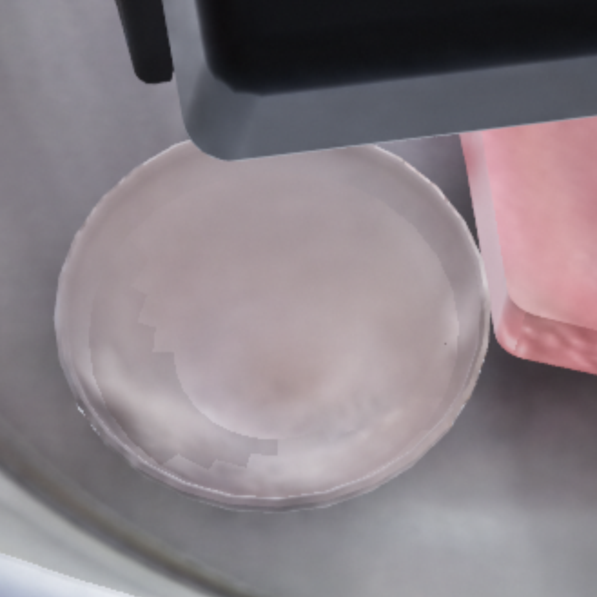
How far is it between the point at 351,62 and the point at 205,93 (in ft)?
0.041

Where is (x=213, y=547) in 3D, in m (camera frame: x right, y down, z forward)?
(-0.009, 0.026, 0.517)

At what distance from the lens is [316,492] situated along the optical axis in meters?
0.490

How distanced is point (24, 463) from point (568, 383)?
5.9 cm

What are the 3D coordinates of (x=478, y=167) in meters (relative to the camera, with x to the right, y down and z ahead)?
(0.019, -0.014, 0.537)

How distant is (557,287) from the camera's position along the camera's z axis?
52.3 centimetres

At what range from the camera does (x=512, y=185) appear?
53.1 cm

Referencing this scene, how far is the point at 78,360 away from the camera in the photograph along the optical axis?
0.501 metres

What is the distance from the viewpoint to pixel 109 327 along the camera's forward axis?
0.506 metres

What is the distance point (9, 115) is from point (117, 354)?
0.058m

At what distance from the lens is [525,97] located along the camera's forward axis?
0.398 m

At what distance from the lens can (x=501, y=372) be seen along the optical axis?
0.530 m

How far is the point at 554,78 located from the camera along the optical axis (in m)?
0.395
